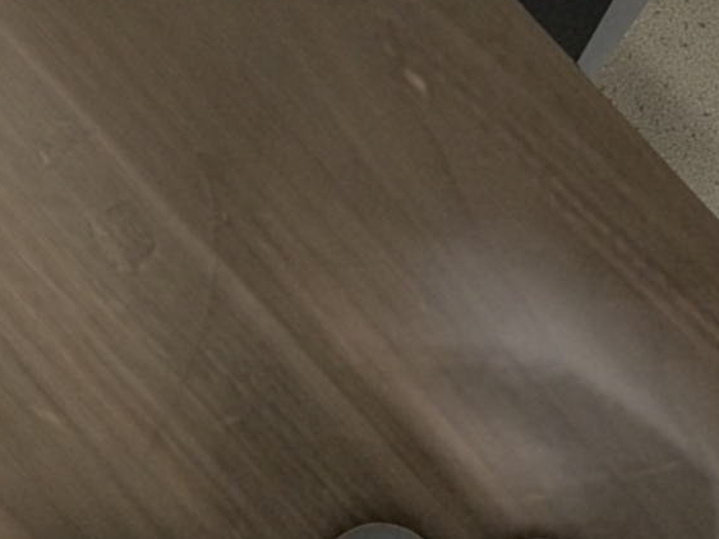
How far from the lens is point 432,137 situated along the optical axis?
11.0cm

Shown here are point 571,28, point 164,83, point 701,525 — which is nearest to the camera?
point 701,525

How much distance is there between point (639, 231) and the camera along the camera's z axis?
0.312 ft

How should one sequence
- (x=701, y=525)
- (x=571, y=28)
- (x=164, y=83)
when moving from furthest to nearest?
(x=571, y=28), (x=164, y=83), (x=701, y=525)

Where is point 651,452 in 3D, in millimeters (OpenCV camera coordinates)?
(79, 50, 90)

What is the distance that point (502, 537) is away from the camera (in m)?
0.10

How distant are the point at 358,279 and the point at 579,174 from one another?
0.07 metres

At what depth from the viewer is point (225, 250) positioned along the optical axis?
121mm

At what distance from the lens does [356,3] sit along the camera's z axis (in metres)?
0.12

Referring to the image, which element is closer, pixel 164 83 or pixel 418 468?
pixel 418 468

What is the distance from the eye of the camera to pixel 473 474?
101 millimetres

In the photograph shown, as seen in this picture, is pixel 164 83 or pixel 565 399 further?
pixel 164 83

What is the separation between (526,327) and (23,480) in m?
0.14

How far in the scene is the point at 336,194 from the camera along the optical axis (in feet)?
0.38

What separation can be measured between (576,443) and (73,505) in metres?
0.14

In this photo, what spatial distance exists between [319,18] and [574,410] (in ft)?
0.42

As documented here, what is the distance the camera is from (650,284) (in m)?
0.09

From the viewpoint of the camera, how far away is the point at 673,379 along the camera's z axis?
9.0 centimetres

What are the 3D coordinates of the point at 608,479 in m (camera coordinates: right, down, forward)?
(0.068, 0.057, 0.093)

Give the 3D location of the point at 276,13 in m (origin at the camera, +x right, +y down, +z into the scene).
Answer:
(-0.019, -0.069, 0.122)

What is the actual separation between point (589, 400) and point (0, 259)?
165 millimetres

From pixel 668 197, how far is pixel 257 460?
13.2 centimetres
